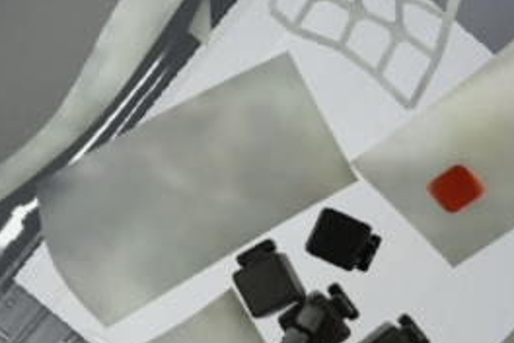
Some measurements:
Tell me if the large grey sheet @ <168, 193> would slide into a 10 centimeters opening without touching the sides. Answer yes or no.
yes

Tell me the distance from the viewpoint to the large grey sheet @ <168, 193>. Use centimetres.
44.8 centimeters

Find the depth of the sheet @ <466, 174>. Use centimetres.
43.5 centimeters

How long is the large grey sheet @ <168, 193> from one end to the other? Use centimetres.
12.0 centimeters

